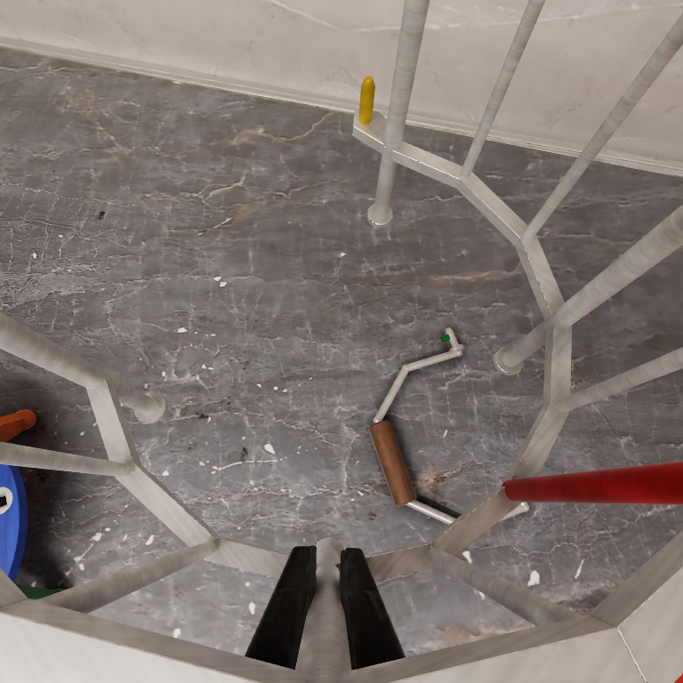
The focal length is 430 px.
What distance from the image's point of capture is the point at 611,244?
15.74 inches

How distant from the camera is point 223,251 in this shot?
1.271ft

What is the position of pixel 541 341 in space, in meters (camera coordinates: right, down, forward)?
(0.068, 0.000, 0.148)

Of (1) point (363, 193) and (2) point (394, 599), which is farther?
(1) point (363, 193)

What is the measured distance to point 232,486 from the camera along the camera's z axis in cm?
32.1

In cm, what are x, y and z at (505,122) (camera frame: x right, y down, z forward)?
(17.2, -23.0, 45.5)

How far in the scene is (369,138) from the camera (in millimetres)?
163

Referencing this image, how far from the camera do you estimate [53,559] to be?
0.302 m

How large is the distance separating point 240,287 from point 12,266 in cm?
19.9

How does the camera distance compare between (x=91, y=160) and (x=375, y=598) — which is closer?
(x=375, y=598)

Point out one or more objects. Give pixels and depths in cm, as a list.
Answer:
- bucket handle (383, 440): 31.8 cm

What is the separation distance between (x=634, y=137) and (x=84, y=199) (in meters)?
0.541

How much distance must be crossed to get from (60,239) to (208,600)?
1.065ft

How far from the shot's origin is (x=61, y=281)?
37.4 cm

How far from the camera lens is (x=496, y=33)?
0.380m

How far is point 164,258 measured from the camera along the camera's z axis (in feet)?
1.259

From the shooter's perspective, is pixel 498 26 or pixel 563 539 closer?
pixel 563 539

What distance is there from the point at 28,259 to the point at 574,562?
501 mm
